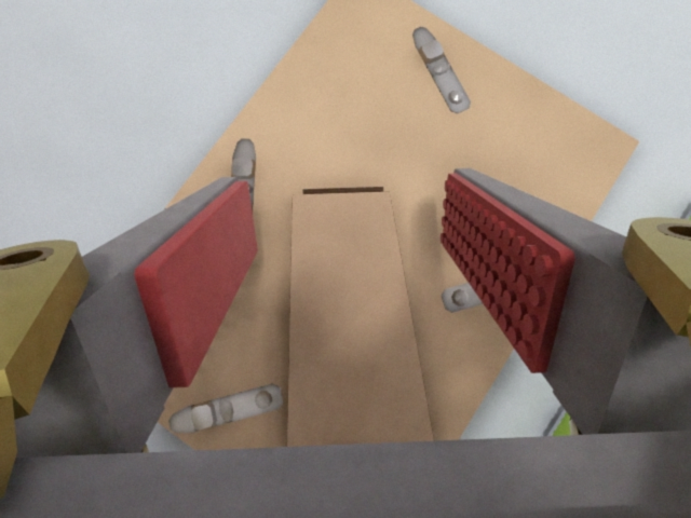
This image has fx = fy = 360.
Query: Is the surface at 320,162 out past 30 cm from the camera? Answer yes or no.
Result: no
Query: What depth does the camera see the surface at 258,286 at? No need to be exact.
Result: 13 cm
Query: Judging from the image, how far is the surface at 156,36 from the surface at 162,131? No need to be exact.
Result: 4 cm
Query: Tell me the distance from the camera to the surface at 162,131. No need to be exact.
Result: 14 cm
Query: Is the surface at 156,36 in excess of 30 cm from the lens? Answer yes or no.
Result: no
